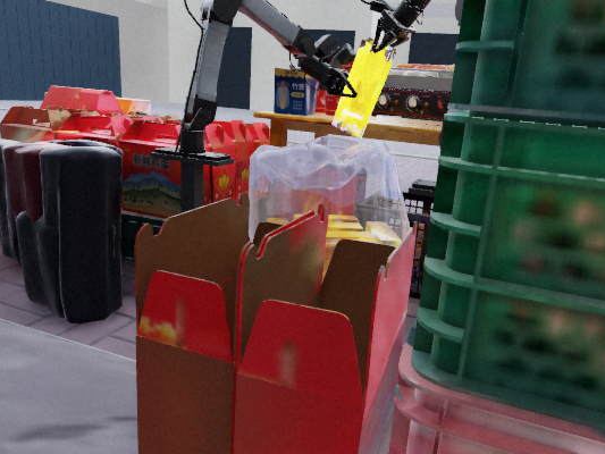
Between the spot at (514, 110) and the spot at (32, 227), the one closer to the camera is the spot at (514, 110).
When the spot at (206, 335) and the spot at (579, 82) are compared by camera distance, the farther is the spot at (206, 335).
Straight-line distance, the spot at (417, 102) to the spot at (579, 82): 145.3 centimetres.
